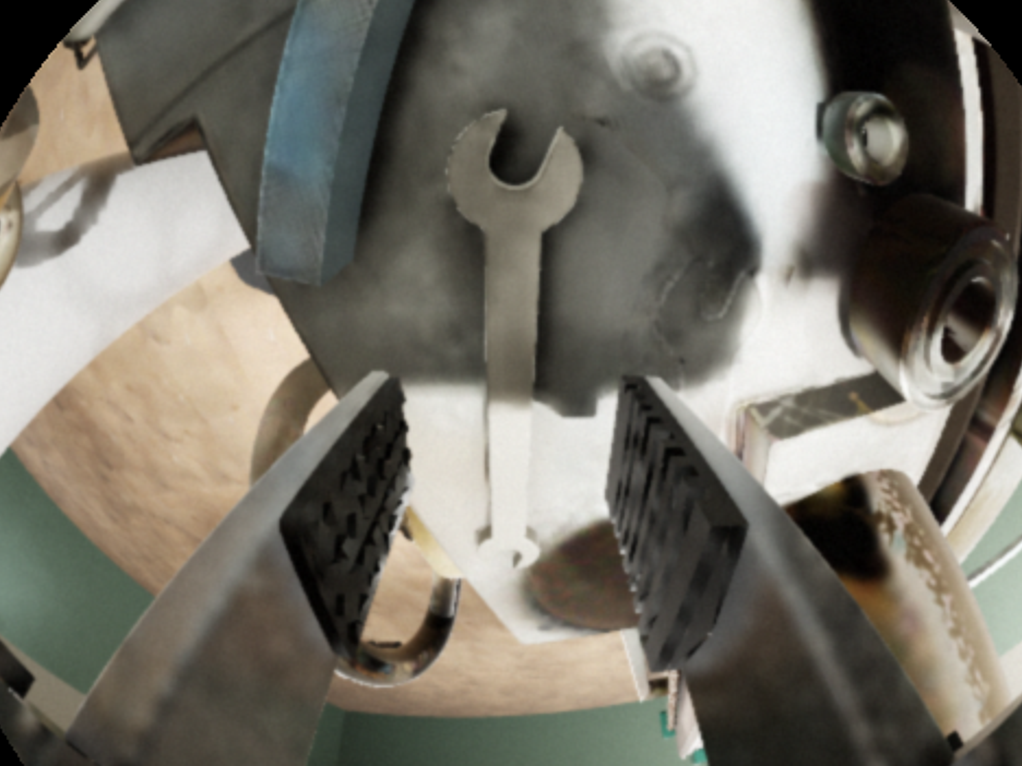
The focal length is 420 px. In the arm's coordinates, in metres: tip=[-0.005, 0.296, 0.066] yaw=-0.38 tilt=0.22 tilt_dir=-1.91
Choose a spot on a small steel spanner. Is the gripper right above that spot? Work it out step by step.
Small steel spanner: at (542, 199)
Spot straight below the gripper: (514, 387)
Error right in the image ≈ 0.004 m
Error up in the image ≈ 0.036 m
Image right, in the arm's axes = (cos(yaw), sin(yaw)) = (cos(-0.38), sin(-0.38)) = (0.929, -0.371)
Image up, in the arm's axes = (-sin(yaw), cos(yaw)) = (0.371, 0.929)
Move = error right × image right + error up × image up = 0.004 × (0.929, -0.371) + 0.036 × (0.371, 0.929) = (0.017, 0.032) m
New position = tip + move = (-0.005, 0.296) + (0.017, 0.032) = (0.012, 0.328) m
Distance to move = √(0.017² + 0.032²) = 0.036 m
Lined up (within 0.02 m)? 0.036 ≥ 0.02, so no
